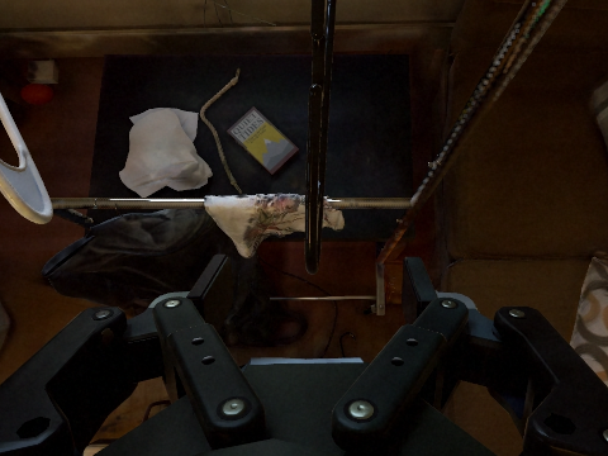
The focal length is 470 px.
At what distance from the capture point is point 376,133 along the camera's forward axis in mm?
1332

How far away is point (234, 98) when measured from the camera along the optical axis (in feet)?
4.54

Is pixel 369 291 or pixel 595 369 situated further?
pixel 369 291

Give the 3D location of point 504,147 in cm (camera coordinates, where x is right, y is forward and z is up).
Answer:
(56.3, 128.5, 22.6)

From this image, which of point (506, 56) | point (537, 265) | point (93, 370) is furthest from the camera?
point (537, 265)

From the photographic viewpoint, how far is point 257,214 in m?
0.89

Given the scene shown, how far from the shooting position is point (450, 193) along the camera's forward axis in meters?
1.31

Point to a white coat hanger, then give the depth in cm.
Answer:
(12, 185), 28.6 cm

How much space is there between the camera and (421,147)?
178.8 centimetres

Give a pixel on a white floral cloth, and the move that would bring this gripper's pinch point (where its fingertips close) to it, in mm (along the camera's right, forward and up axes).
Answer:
[271,217], offset (-66, 714, 38)

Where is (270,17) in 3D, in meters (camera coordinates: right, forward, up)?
(-0.127, 1.836, 0.815)

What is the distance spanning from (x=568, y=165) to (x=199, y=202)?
1028 mm

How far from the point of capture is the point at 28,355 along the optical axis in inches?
67.93

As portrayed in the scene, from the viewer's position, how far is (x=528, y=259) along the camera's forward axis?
1222mm

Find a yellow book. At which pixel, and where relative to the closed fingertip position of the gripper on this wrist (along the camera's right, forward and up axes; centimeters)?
(278, 155), offset (-7.6, 112.2, 22.0)

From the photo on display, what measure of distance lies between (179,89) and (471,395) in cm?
116.9

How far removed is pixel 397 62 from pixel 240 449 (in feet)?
4.72

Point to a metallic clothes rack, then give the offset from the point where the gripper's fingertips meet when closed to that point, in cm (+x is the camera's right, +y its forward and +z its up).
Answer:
(483, 99), offset (17.1, 25.9, 14.4)

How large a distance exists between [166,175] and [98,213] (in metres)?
0.22

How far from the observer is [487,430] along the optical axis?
3.822ft

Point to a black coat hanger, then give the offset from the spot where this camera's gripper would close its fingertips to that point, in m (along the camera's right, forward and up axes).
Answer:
(313, 228), offset (-0.001, 0.060, 0.017)

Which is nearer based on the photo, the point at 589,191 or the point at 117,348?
the point at 117,348
